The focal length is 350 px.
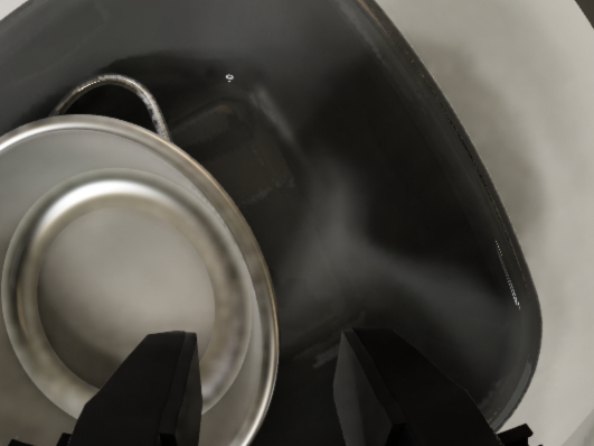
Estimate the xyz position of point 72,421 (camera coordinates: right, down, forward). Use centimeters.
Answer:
(-8.9, 8.4, 10.6)

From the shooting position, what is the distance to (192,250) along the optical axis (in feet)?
0.426

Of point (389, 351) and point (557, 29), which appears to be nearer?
point (389, 351)

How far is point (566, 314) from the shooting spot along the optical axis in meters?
0.088

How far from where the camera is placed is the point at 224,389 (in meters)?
0.122

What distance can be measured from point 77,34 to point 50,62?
13 mm

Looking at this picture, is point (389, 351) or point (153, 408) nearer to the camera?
point (153, 408)

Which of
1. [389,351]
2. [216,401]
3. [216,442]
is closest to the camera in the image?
[389,351]

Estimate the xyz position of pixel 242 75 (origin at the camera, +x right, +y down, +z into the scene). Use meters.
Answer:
(-0.021, -0.060, 0.133)

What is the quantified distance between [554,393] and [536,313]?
0.038 m

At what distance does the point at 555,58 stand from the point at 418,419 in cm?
12.6

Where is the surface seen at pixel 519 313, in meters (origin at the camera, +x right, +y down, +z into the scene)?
(0.061, 0.024, 0.080)

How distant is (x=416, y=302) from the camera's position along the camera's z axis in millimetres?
118

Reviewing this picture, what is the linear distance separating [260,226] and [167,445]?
9.8 cm

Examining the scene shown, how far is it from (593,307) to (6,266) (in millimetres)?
228

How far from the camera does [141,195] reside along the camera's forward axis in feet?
0.419

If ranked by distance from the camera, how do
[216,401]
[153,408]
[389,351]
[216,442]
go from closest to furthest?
[153,408], [389,351], [216,442], [216,401]

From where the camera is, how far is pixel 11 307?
0.112 meters

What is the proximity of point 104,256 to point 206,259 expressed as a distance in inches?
1.68

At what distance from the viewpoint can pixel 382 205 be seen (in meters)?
0.112

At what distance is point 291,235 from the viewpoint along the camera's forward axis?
0.450 feet

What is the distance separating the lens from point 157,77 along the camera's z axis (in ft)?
0.393
